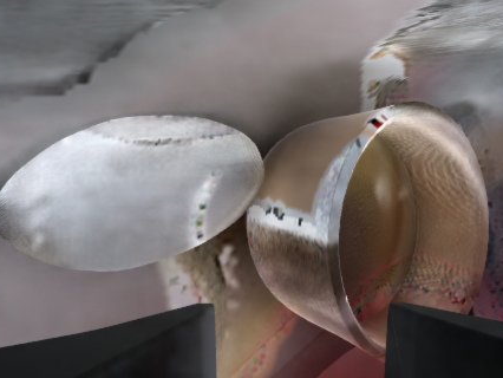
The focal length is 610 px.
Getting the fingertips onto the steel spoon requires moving 3.8 centimetres left, 1.4 centimetres up and 5.5 centimetres forward.
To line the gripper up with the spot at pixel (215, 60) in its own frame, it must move 3.7 centimetres up.
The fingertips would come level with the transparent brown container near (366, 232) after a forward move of 7.5 centimetres.
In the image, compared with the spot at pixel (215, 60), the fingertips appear lower.
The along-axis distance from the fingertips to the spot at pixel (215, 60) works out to 5.0 centimetres.
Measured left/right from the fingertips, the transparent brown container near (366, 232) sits 2.1 centimetres right.
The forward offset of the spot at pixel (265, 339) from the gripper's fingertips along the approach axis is 7.9 centimetres.
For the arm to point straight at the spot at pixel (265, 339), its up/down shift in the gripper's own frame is 4.2 centimetres down.
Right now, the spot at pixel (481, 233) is 8.9 centimetres from the gripper tips.
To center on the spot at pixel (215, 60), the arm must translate left.
